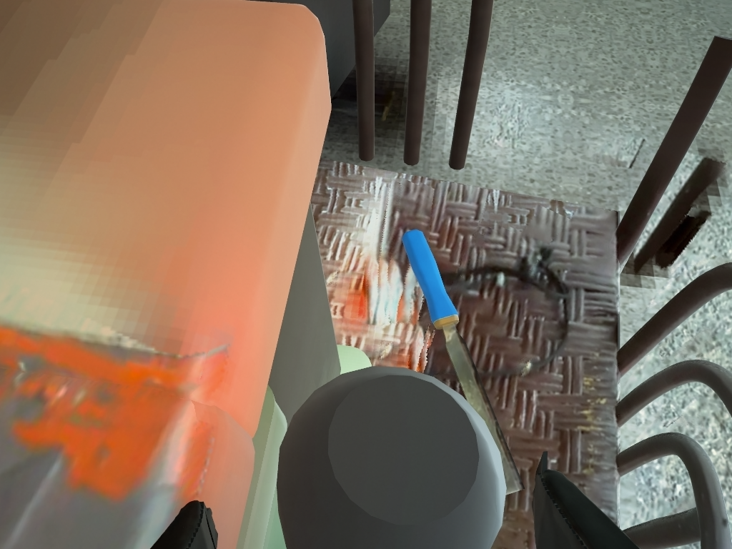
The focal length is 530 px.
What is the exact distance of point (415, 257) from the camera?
19.05 inches

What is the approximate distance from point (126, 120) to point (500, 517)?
0.129 m

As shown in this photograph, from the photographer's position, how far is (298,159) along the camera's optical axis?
155 millimetres

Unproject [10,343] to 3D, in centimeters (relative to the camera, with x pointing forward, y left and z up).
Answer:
(10.9, 7.3, -1.4)

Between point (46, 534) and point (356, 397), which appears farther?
point (46, 534)

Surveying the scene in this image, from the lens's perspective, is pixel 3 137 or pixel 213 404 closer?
pixel 213 404

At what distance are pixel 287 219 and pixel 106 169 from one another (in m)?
0.047

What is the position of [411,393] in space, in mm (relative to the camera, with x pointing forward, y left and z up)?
(62, -5, -14)

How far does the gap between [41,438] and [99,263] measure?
0.124ft

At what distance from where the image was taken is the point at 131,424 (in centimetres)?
10.1

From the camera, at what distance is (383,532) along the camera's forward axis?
5.3 centimetres

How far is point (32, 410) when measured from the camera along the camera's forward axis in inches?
4.04

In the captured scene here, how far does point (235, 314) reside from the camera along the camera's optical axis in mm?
119

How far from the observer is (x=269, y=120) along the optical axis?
14.1 cm

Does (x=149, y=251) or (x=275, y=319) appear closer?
(x=149, y=251)

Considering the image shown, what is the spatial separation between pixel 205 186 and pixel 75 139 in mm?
39

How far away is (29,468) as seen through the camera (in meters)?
0.097
